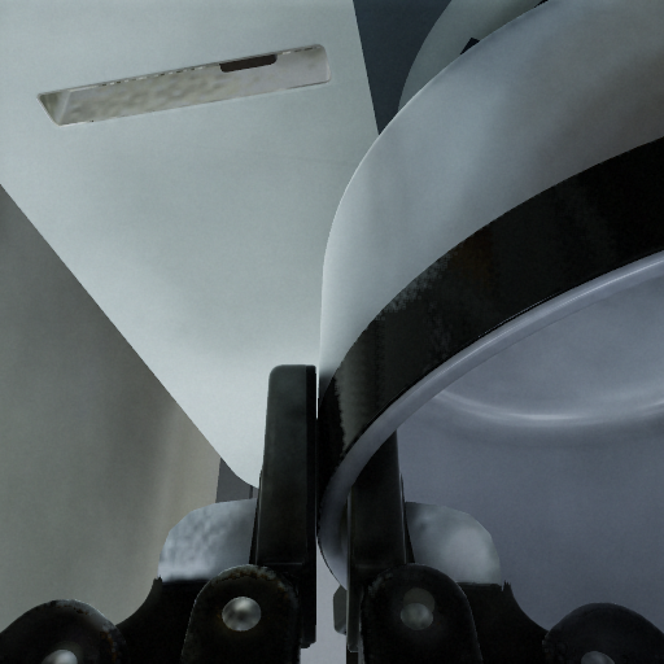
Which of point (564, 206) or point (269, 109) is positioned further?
point (269, 109)

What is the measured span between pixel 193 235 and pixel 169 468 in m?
0.527

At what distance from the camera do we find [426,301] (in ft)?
0.268

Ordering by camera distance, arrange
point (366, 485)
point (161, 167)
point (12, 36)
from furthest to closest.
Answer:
point (161, 167), point (12, 36), point (366, 485)

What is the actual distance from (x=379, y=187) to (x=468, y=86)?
1.9 centimetres

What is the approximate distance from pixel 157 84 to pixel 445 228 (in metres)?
0.101

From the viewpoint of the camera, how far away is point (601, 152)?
0.247 feet

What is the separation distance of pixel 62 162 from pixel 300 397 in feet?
0.323

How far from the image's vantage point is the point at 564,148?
7.9cm

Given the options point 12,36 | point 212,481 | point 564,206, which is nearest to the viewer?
point 564,206

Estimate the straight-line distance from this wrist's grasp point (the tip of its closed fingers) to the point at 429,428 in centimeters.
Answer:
5.5

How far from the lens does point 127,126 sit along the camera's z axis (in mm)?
160

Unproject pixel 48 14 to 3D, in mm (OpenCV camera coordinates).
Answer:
(-54, -60, 137)

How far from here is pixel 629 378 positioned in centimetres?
17.2

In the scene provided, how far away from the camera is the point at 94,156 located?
16.7 centimetres

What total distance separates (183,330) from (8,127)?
8.4 centimetres

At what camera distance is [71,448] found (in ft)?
1.698

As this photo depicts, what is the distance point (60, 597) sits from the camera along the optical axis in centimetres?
48.4

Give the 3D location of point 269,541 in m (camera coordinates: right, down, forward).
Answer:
(-0.008, 0.025, 0.087)

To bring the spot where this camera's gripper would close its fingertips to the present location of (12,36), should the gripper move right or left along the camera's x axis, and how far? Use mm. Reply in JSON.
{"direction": "left", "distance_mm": 62}

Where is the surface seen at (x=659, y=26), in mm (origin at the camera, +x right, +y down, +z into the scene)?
(38, -36, 85)

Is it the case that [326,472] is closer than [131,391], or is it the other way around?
[326,472]

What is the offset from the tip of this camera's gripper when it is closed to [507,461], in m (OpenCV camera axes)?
(0.043, 0.019, 0.055)

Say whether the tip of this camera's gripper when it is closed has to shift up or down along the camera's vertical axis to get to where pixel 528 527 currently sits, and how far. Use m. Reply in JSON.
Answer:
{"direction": "down", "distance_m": 0.032}

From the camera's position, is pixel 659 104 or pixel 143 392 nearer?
pixel 659 104

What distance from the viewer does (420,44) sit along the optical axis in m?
0.142

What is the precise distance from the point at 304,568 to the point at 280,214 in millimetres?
113
